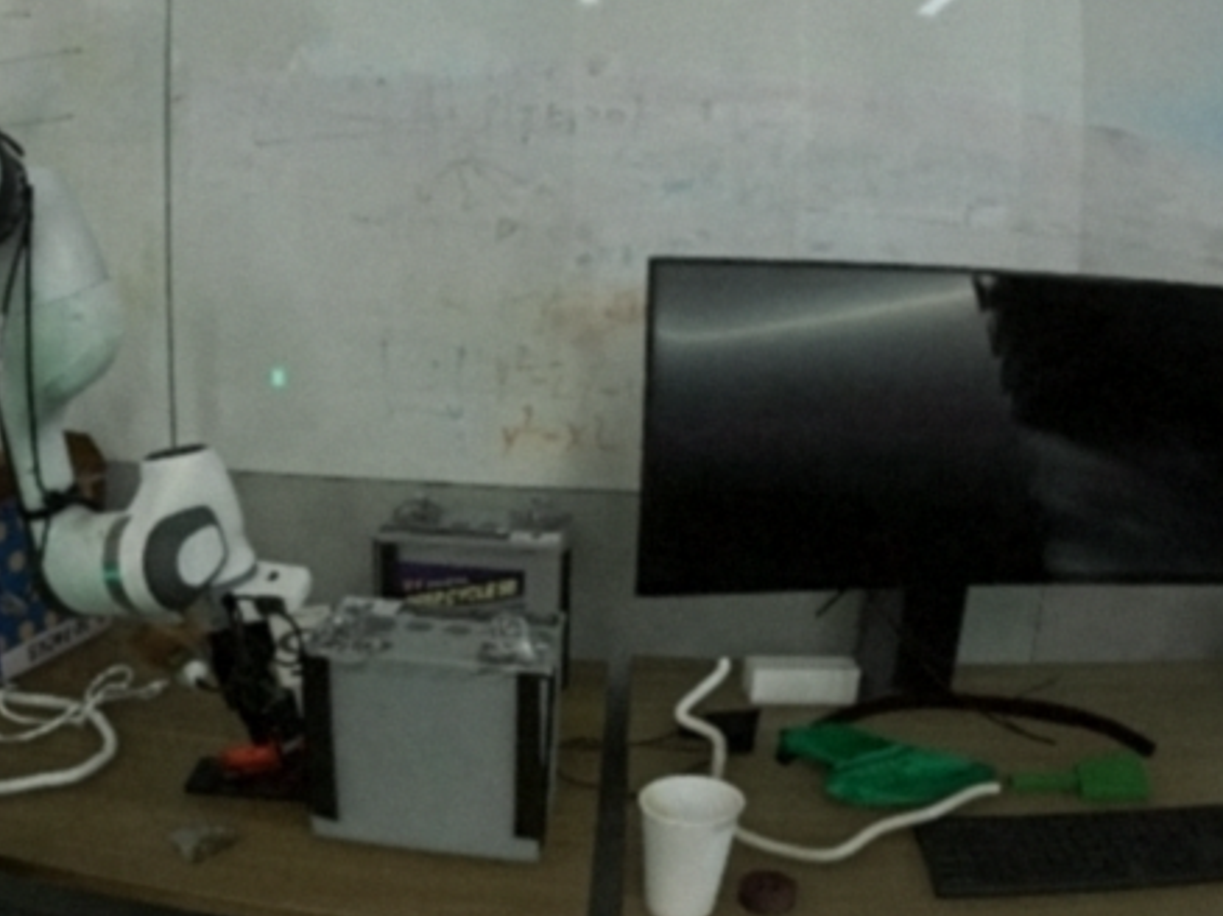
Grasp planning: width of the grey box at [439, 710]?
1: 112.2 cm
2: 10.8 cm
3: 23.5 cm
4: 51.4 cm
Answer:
3: 23.5 cm
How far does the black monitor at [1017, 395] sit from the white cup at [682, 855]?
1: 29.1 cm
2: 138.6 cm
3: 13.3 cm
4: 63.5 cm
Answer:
4: 63.5 cm
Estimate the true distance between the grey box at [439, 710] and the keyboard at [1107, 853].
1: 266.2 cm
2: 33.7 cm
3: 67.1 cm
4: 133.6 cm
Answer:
3: 67.1 cm
